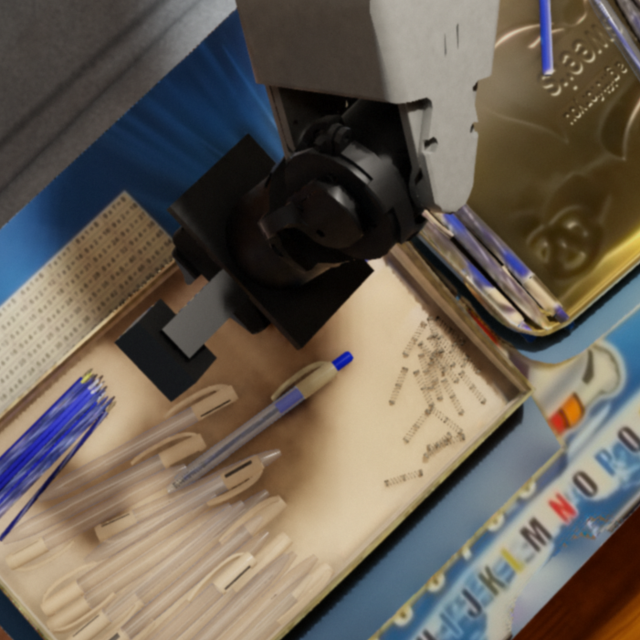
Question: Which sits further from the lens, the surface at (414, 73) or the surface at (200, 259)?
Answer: The surface at (200, 259)

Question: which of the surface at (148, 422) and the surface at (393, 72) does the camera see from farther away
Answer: The surface at (148, 422)

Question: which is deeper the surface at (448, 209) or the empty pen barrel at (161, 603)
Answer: The empty pen barrel at (161, 603)

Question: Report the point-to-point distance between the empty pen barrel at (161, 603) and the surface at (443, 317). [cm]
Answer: 24.2 cm

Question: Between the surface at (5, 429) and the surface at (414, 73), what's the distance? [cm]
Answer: 39.2 cm

